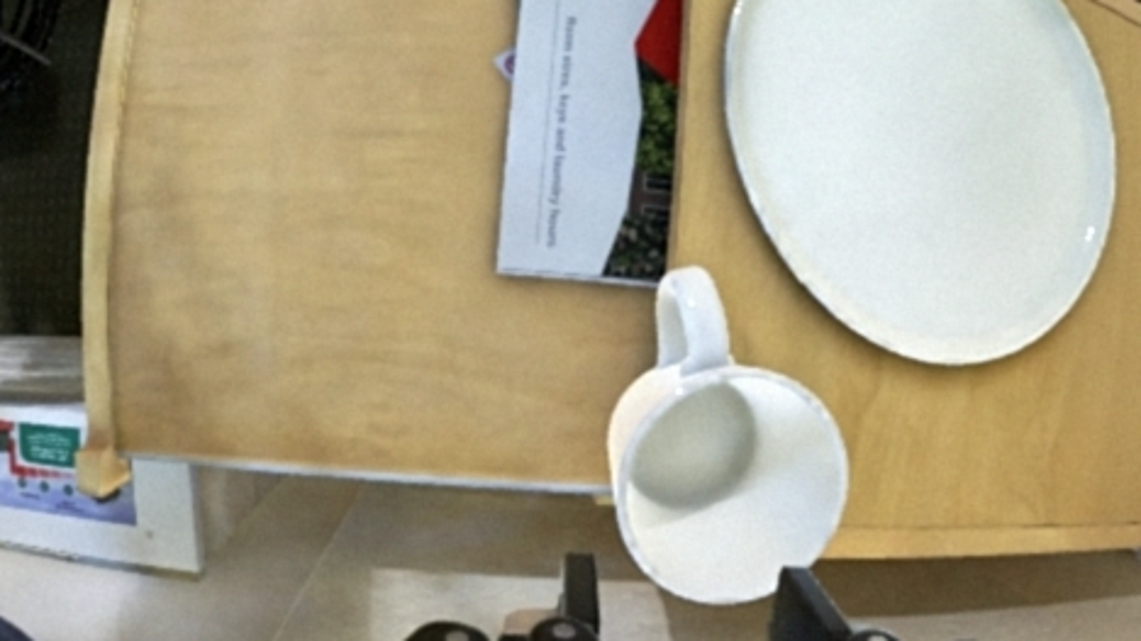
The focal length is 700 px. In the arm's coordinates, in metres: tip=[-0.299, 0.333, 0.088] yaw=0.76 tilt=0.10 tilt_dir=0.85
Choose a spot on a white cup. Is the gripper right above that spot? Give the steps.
White cup: pixel (713, 439)
Going straight down, the gripper lands at: (626, 487)
Error right in the picture ≈ 0.060 m
Error up in the picture ≈ -0.001 m
Picture right, in the arm's axes = (cos(yaw), sin(yaw)) = (cos(0.76), sin(0.76)) = (0.725, 0.689)
Picture up, in the arm's axes = (-sin(yaw), cos(yaw)) = (-0.689, 0.725)
Move = error right · picture right + error up · picture up = 0.060 · (0.725, 0.689) + (-0.001) · (-0.689, 0.725) = (0.044, 0.041) m
New position = tip + move = (-0.299, 0.333) + (0.044, 0.041) = (-0.255, 0.374) m
Distance to move = √(0.044² + 0.041²) = 0.060 m
Lined up (within 0.02 m)? 0.060 ≥ 0.02, so no
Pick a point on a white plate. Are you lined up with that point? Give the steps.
White plate: pixel (861, 79)
Going straight down, the gripper lands at: (626, 487)
Error right in the picture ≈ 0.124 m
Error up in the picture ≈ 0.196 m
Picture right, in the arm's axes = (cos(yaw), sin(yaw)) = (cos(0.76), sin(0.76)) = (0.725, 0.689)
Picture up, in the arm's axes = (-sin(yaw), cos(yaw)) = (-0.689, 0.725)
Move = error right · picture right + error up · picture up = 0.124 · (0.725, 0.689) + 0.196 · (-0.689, 0.725) = (-0.045, 0.228) m
New position = tip + move = (-0.299, 0.333) + (-0.045, 0.228) = (-0.344, 0.561) m
Distance to move = √((-0.045)² + 0.228²) = 0.232 m
Lined up (within 0.02 m)? 0.232 ≥ 0.02, so no
